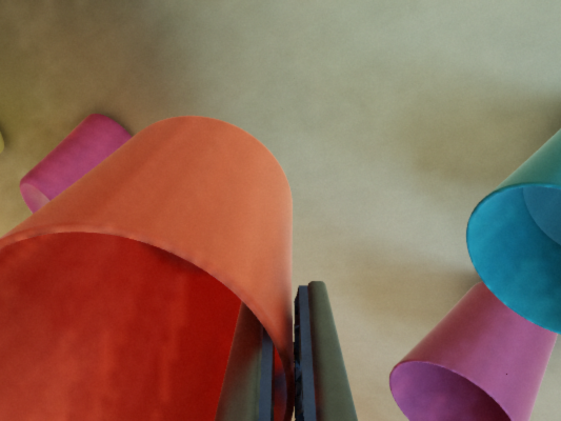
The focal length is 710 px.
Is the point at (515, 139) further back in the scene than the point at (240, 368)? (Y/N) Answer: Y.
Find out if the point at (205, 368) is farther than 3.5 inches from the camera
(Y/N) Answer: Y.
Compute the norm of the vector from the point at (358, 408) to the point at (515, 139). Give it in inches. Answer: Roughly 13.4 inches.
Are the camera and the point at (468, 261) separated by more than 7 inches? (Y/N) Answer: Y.
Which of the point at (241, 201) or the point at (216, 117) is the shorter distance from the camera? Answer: Should be the point at (241, 201).
